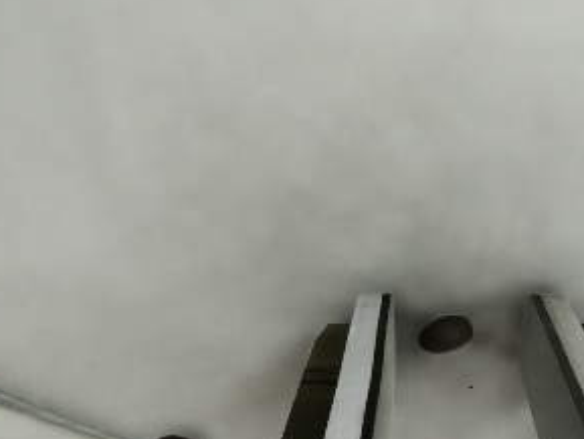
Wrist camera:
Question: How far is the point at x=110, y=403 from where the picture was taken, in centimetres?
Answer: 11.7

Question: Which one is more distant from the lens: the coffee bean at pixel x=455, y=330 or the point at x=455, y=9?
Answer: coffee bean at pixel x=455, y=330

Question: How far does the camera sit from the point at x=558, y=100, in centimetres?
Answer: 5.8

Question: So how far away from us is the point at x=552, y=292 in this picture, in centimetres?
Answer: 7.3

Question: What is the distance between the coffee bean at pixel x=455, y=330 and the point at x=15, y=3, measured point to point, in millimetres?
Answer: 90

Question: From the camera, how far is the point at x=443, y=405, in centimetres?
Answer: 9.3

